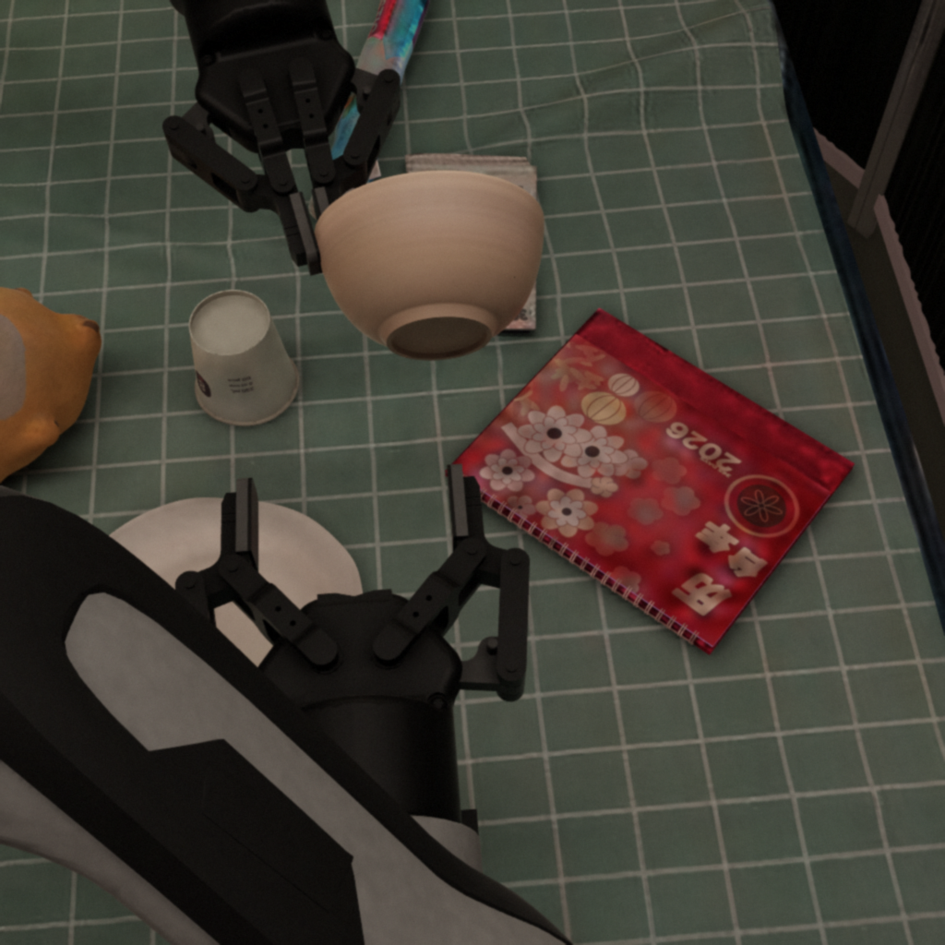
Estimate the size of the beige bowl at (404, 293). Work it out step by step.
Real size: about 10.8 cm
Edge pixels: (328, 286), (543, 243)
Size in the image = sqrt((543 - 328)^2 + (286 - 243)^2) = 219 px
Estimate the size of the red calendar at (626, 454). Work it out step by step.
Real size: about 21.3 cm
Edge pixels: (525, 385), (781, 560)
Size in the image = sqrt((781 - 525)^2 + (560 - 385)^2) = 310 px
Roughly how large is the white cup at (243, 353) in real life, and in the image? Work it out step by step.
Real size: about 9.6 cm
Edge pixels: (238, 289), (250, 426)
Size in the image = sqrt((250 - 238)^2 + (426 - 289)^2) = 138 px
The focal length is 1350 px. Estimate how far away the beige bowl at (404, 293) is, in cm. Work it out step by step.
Depth = focal length * real size / size in the image = 1350 * 10.8 / 219 = 66.6 cm
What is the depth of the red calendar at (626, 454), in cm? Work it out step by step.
Depth = focal length * real size / size in the image = 1350 * 21.3 / 310 = 92.8 cm
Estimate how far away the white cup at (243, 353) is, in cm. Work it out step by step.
Depth = focal length * real size / size in the image = 1350 * 9.6 / 138 = 93.9 cm
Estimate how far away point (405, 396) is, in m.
0.96
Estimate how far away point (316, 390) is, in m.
0.96
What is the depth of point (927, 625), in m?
0.86
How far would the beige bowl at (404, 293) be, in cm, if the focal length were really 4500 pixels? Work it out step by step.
Depth = focal length * real size / size in the image = 4500 * 10.8 / 219 = 221.9 cm
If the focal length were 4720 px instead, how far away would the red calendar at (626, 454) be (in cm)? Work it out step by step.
Depth = focal length * real size / size in the image = 4720 * 21.3 / 310 = 324.3 cm
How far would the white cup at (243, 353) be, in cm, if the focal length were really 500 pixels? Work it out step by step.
Depth = focal length * real size / size in the image = 500 * 9.6 / 138 = 34.8 cm
